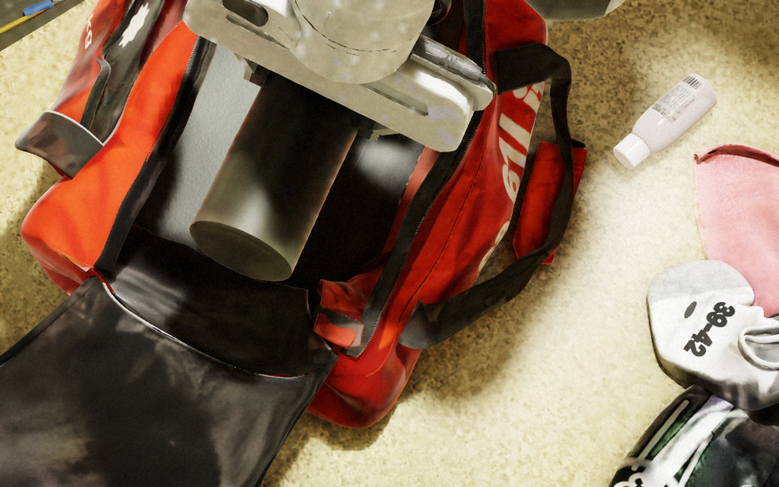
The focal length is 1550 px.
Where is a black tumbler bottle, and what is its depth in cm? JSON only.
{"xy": [287, 186], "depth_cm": 101.8}
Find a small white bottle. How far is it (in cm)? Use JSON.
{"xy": [660, 135], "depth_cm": 127.3}
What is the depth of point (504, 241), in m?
1.284
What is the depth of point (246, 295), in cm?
118.6
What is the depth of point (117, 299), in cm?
109.7
